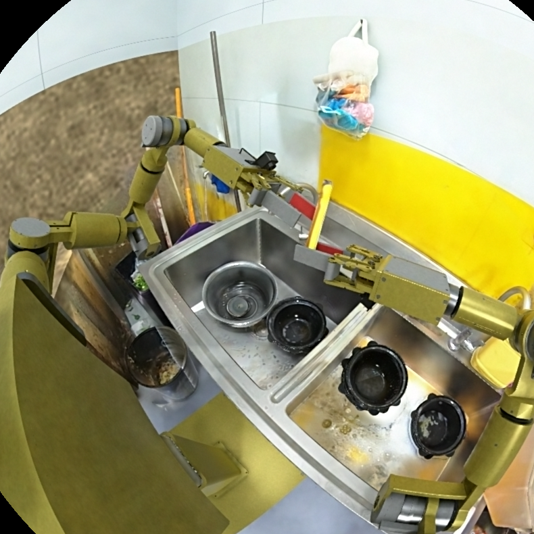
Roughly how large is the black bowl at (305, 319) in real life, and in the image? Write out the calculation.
Physical size ≈ 19.5 cm
Opposite edges: (266, 322), (326, 322)
Apparent size = 326 - 266 = 60 px
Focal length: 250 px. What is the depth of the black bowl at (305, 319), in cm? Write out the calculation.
Depth = focal length * physical size / apparent size = 250 * 19.5 / 60 = 81.2 cm
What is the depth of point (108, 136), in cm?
89.1
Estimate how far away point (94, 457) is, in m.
0.115
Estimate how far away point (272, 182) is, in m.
0.370
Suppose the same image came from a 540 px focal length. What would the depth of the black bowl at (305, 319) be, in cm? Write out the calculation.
Depth = focal length * physical size / apparent size = 540 * 19.5 / 60 = 175.5 cm
